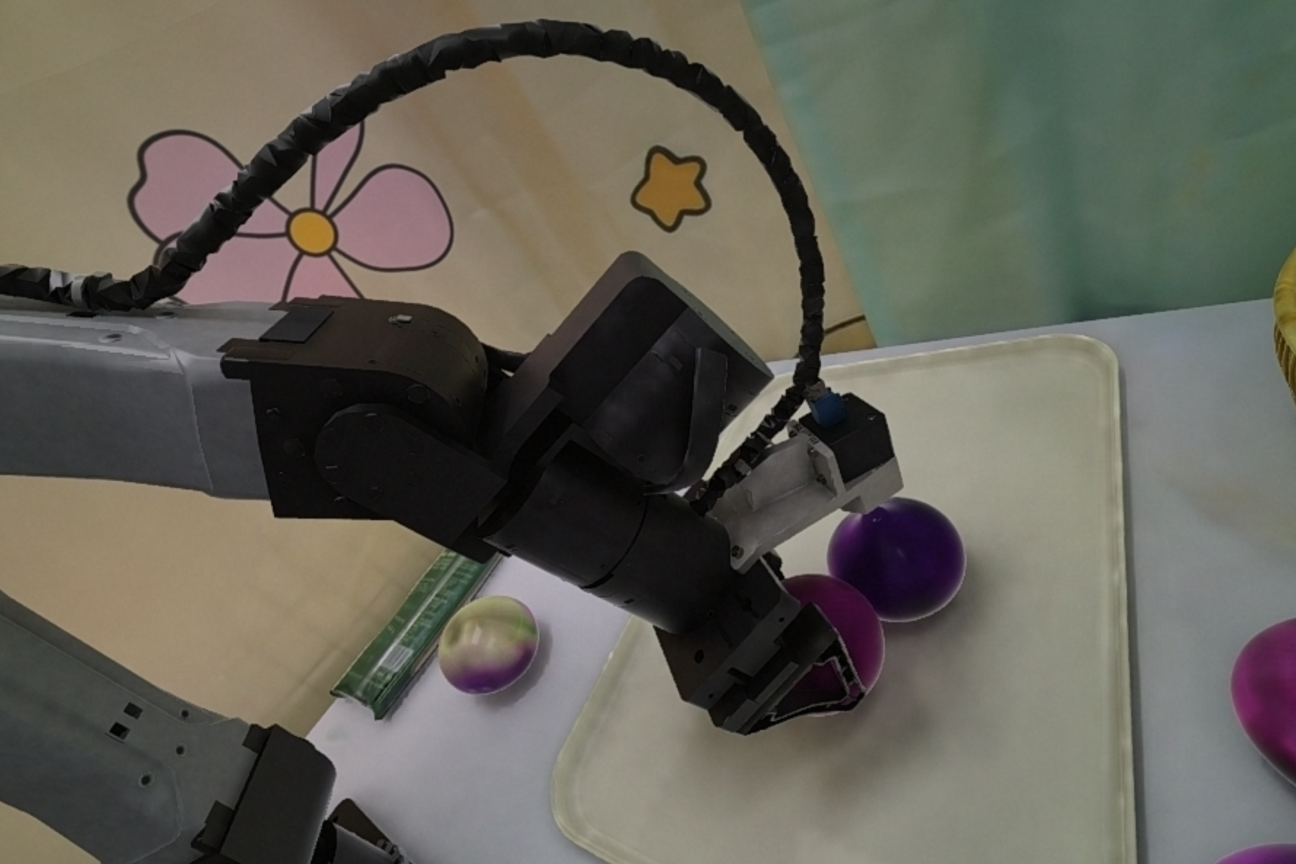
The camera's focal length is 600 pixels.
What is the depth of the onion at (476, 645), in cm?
46.7
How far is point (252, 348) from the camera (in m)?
0.183
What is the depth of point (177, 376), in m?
0.178
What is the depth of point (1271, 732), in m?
0.216
